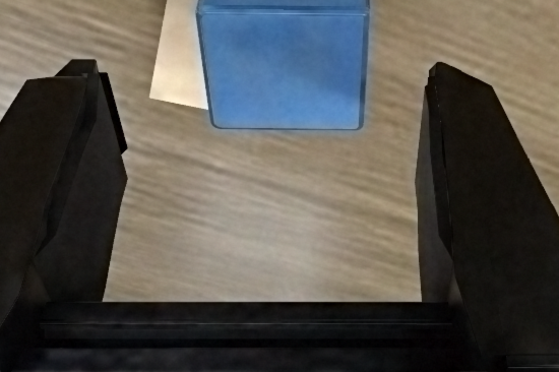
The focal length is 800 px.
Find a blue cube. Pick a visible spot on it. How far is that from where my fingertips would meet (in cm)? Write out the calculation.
Where the fingertips would meet: pixel (269, 115), depth ≈ 13.3 cm
Blue cube: pixel (277, 11), depth ≈ 13.2 cm
Forward = object depth - fingertip depth = 13.2 - 13.3 = -0.1 cm
Right of the fingertips ≈ 0.2 cm
Down from the fingertips ≈ -1.7 cm
Distance = √(forward² + right² + down²) = √((-0.1)² + 0.2² + (-1.7)²) = 1.7 cm
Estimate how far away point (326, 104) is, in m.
0.147
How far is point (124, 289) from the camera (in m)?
0.296
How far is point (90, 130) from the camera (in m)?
0.118
